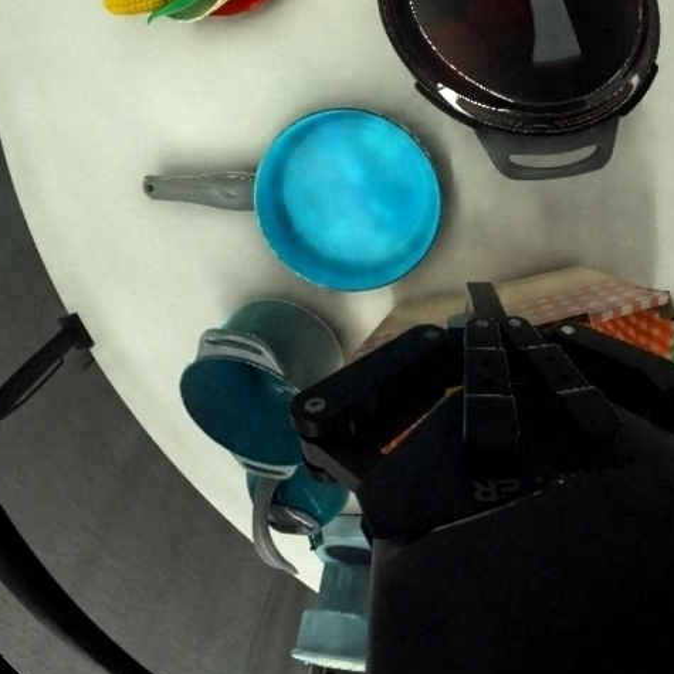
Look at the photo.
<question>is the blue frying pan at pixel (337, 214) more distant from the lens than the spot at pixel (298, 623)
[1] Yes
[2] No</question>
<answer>2</answer>
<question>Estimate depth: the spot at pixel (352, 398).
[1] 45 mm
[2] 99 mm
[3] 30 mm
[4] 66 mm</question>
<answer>2</answer>
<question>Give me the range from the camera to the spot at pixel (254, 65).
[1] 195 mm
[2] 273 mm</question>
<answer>1</answer>
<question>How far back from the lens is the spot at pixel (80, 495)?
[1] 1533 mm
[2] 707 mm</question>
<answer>2</answer>
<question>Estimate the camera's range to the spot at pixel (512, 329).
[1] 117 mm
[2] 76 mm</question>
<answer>1</answer>
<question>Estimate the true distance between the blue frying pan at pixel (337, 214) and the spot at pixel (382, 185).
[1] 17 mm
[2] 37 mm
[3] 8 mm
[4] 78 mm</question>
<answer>2</answer>
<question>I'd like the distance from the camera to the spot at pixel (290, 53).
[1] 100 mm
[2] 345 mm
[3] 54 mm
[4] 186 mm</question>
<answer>4</answer>
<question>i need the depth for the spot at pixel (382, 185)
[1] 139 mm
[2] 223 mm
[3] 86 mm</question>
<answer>2</answer>
